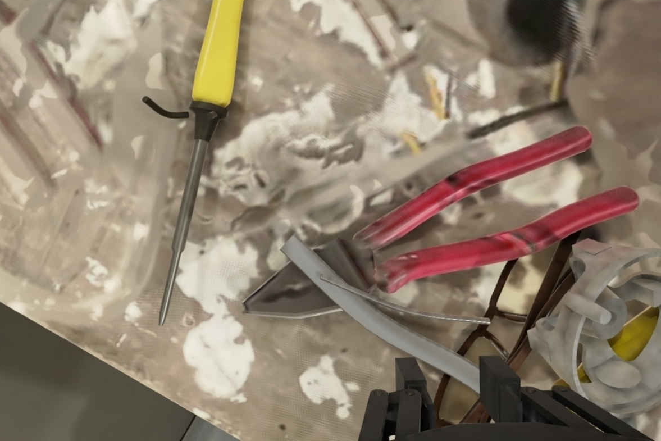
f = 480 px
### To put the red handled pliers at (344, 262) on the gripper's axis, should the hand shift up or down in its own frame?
Up.

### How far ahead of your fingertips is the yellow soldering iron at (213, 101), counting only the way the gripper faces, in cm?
Approximately 7.8 cm.

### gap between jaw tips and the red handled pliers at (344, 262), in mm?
Approximately 89 mm.

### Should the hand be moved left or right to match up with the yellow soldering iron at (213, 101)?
Left.

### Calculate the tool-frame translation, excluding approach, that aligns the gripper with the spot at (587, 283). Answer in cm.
Right by 7.0 cm, then up by 3.1 cm.

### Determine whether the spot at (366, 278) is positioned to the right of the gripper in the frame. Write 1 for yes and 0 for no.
0

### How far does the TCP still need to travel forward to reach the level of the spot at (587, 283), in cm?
Approximately 2.9 cm.

